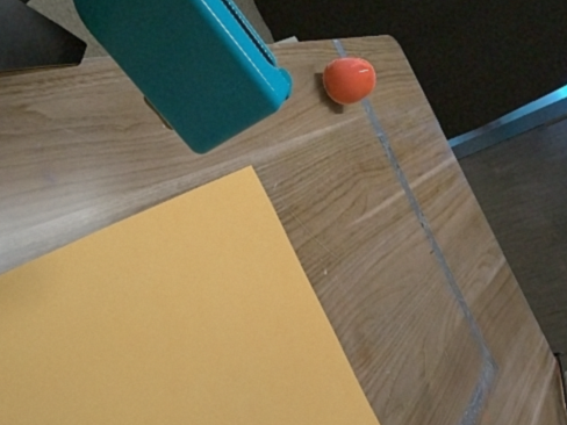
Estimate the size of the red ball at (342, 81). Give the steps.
True size ~ 5.9 cm
Edge pixels: (323, 81), (374, 81)
Size in the image = 374 - 323 = 51 px
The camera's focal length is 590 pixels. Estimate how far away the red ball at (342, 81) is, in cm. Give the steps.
Depth = focal length * true size / size in the image = 590 * 5.9 / 51 = 68.3 cm
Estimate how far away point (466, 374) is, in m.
0.68
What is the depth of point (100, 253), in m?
0.38
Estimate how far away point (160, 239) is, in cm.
42.4
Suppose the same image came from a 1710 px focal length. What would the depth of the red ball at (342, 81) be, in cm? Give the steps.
Depth = focal length * true size / size in the image = 1710 * 5.9 / 51 = 197.8 cm
